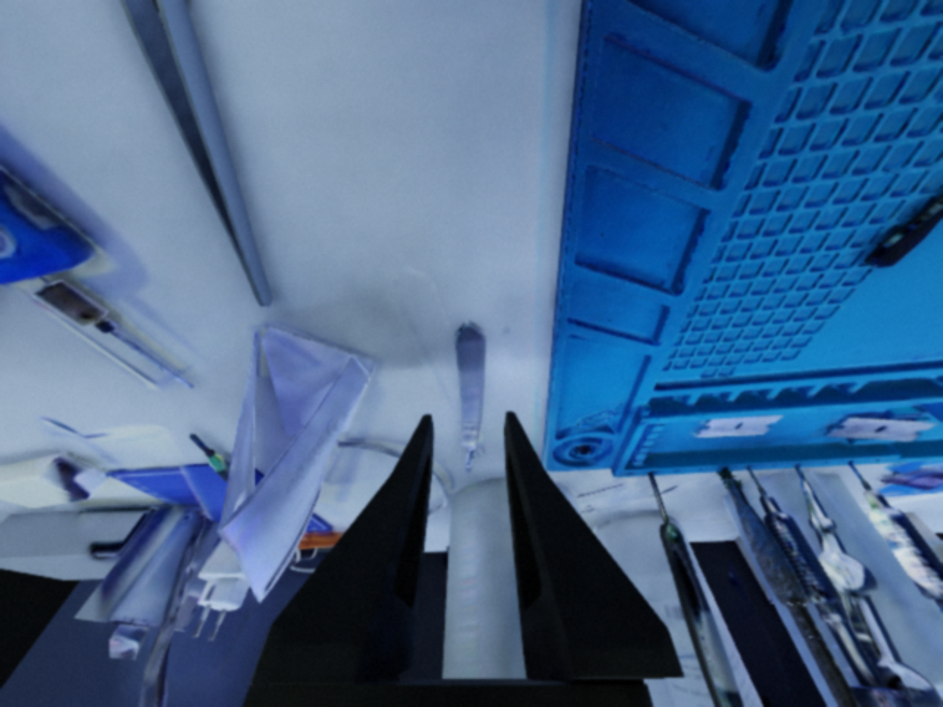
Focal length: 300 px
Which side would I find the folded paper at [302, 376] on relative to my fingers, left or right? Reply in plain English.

Left for the folded paper at [302, 376].

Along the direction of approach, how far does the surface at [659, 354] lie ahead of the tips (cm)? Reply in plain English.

Approx. 2.2cm.

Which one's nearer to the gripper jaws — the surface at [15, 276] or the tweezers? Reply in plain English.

It would be the tweezers.

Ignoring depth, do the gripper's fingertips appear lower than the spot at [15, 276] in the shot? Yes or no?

Yes.

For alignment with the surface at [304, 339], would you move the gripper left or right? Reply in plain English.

Hmm, left.

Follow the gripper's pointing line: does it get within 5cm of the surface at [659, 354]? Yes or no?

no

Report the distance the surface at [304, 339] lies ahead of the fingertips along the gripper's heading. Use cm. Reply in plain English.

2.5cm or so.

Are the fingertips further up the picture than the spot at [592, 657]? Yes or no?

Yes.

